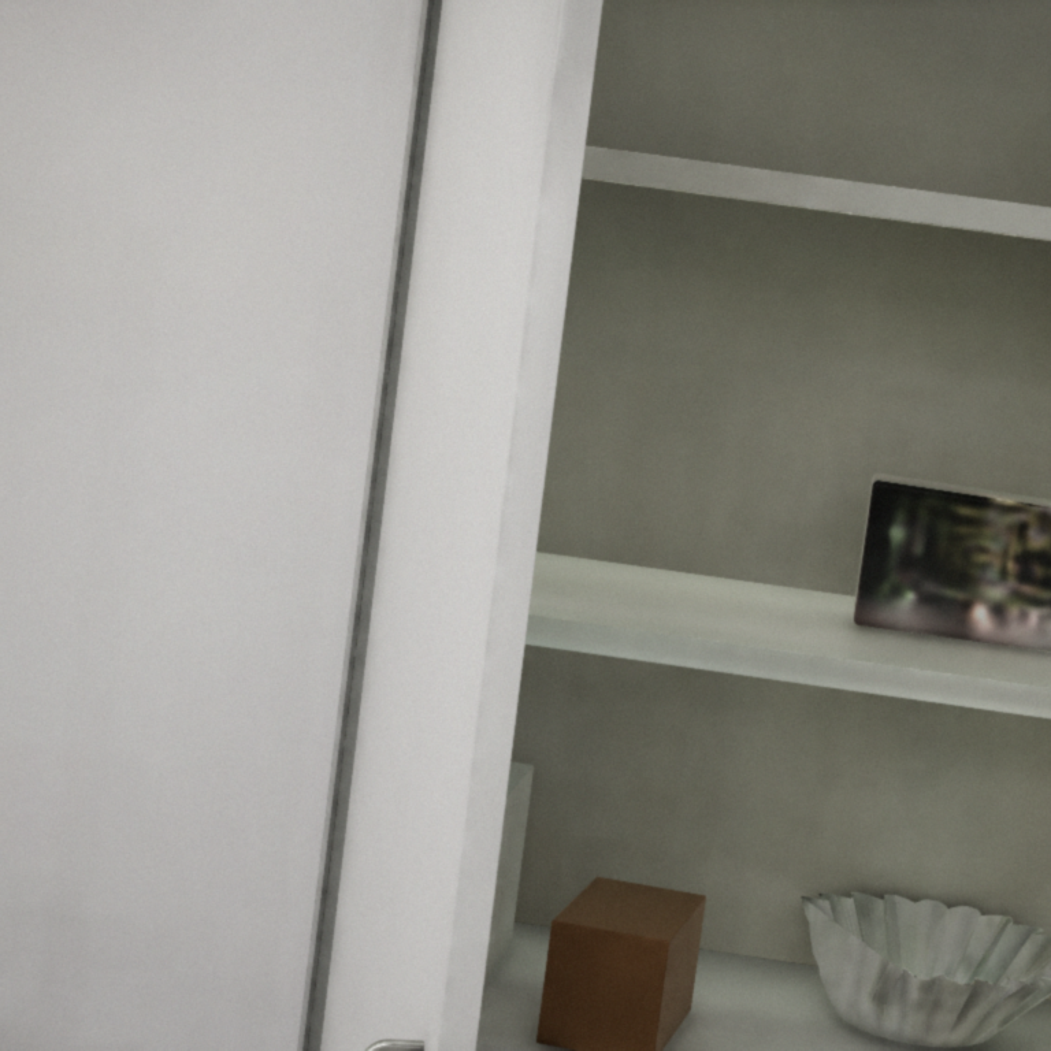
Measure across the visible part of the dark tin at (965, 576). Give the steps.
True size: about 10.2 cm
Opposite edges: (957, 639), (978, 488)
Apparent size = sqrt((978 - 957)^2 + (639 - 488)^2) = 152 px
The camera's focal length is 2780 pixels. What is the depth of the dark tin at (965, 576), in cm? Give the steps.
Distance from the camera = focal length * true size / apparent size = 2780 * 10.2 / 152 = 186.6 cm
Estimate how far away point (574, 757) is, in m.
2.02
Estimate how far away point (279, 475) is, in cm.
169.0
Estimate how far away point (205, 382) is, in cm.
168.7
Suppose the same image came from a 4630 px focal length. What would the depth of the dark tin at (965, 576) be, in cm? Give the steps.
Distance from the camera = focal length * true size / apparent size = 4630 * 10.2 / 152 = 310.7 cm
